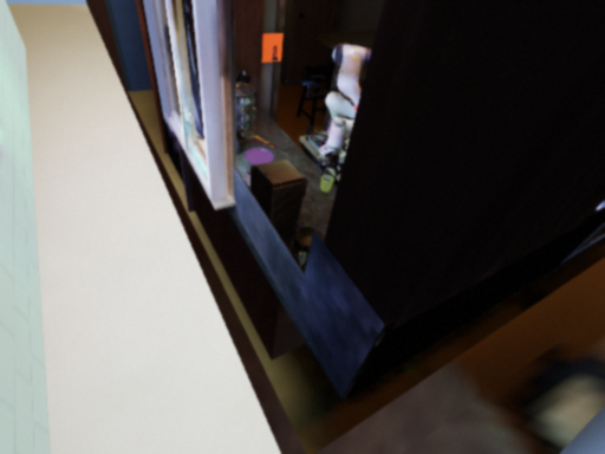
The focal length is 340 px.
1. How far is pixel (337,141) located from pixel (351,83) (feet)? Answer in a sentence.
It comes to 1.0ft.
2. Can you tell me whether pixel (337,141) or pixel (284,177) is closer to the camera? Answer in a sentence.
Pixel (284,177) is closer to the camera.
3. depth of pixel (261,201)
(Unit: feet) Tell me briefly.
Maybe 5.2ft.
